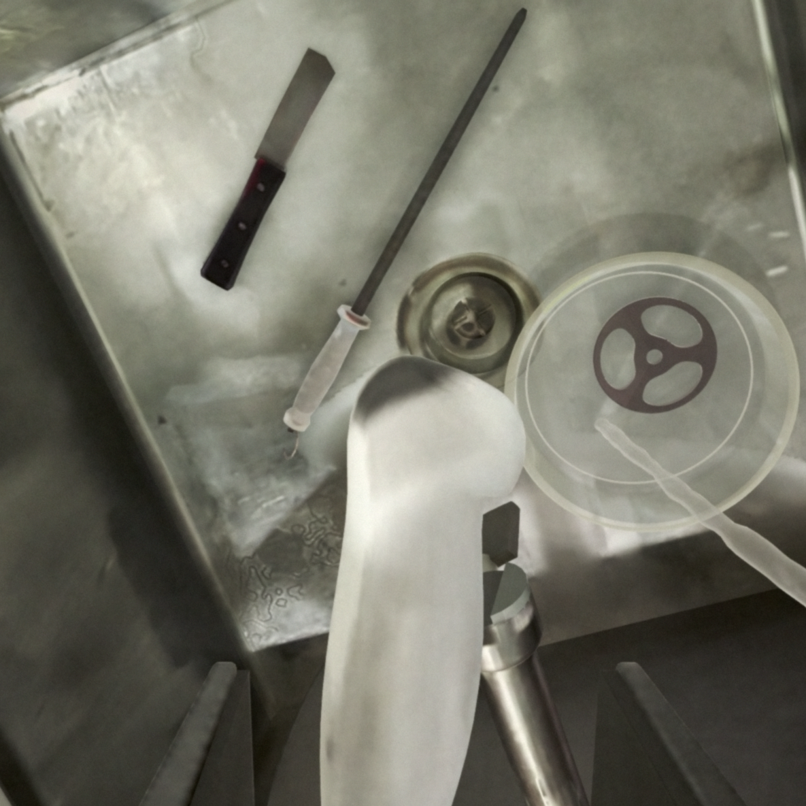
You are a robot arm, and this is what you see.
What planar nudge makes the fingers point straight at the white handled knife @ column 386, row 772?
left by 0.7 cm; down by 1.6 cm

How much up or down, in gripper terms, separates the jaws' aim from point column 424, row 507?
up by 4.0 cm

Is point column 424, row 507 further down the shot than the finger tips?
no

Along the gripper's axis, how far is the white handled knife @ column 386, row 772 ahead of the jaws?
1.3 cm

